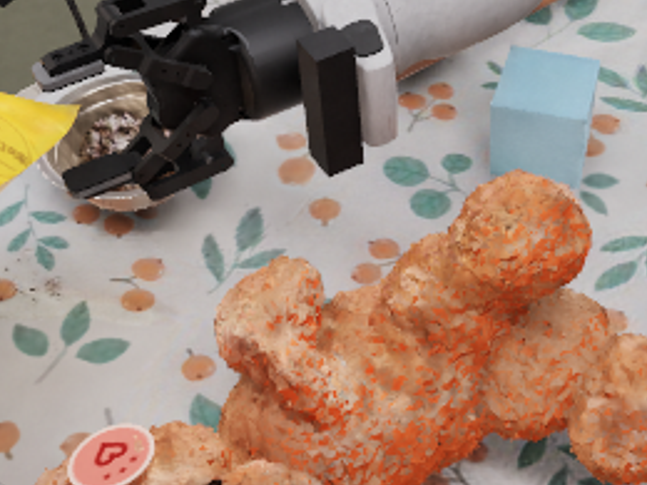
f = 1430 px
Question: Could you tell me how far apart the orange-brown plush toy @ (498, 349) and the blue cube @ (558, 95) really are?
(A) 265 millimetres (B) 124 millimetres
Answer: A

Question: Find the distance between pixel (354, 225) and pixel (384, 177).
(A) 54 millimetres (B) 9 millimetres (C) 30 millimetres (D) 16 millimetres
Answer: A

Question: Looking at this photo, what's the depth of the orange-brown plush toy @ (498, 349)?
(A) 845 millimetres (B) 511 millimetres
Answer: A

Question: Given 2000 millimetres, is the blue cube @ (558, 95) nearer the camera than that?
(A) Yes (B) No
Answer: A

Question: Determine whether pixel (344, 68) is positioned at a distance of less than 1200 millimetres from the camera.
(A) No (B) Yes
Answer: B

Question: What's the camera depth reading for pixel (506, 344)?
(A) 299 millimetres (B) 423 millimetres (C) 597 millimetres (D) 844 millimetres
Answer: D

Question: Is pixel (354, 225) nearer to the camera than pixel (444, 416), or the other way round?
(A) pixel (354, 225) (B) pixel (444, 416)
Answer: B

